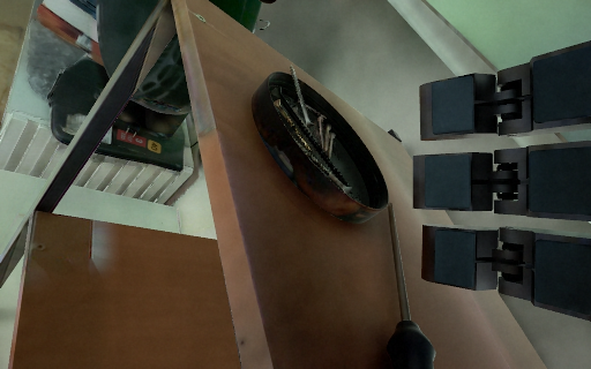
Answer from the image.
* **Distance (point (8,233), the black screw seen at (276,91)):** 74.9 cm
* **Distance (point (414,284), the grey bubble wrap seen at (42,70)):** 95.1 cm
* **Distance (point (225,300), point (155,144)):** 53.6 cm
* **Distance (point (16,233), point (0,127)):** 54.0 cm
* **front-most of the black screw seen at (276,91), the grey bubble wrap seen at (42,70):** The black screw
* **nearer to lens (point (449,345) / point (225,300)):** Point (449,345)
* **depth reading for point (0,127):** 81.2 cm
